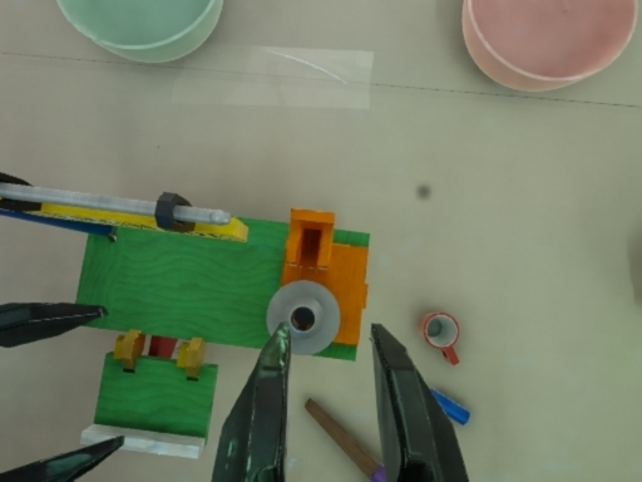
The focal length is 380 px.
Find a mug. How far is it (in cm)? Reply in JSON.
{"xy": [439, 335], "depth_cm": 31.4}
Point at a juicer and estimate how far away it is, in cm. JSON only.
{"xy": [329, 304], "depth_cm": 19.3}
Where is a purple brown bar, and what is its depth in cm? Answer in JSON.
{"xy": [361, 457], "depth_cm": 29.7}
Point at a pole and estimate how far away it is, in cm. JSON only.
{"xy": [107, 203], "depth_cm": 12.6}
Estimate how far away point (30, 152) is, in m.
0.334
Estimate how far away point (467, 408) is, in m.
0.314
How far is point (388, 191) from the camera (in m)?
0.333
